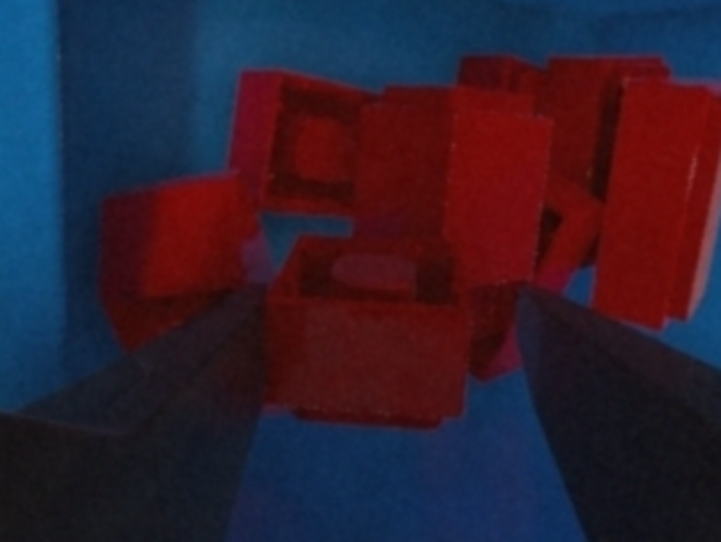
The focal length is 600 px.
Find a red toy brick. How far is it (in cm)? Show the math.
Location: (662, 258)
Edge pixels: (637, 326), (687, 78)
Apparent span = √((687 − 637)² + (326 − 78)²) = 253 px
Actual span ≈ 6.5 cm
Depth = focal length × actual span / apparent span = 600 × 6.5 / 253 = 15.4 cm
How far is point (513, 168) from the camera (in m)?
0.132
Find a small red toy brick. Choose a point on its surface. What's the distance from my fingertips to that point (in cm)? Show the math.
Where the fingertips would meet: pixel (395, 313), depth ≈ 11.0 cm
Small red toy brick: pixel (336, 343), depth ≈ 9.3 cm
Forward = object depth − fingertip depth = 9.3 − 11.0 = -1.7 cm
Right of the fingertips ≈ -1.0 cm
Down from the fingertips ≈ 0.2 cm
Distance = √(forward² + right² + down²) = √((-1.7)² + (-1.0)² + 0.2²) = 2.0 cm
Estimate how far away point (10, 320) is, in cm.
8.6
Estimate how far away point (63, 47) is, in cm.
12.6
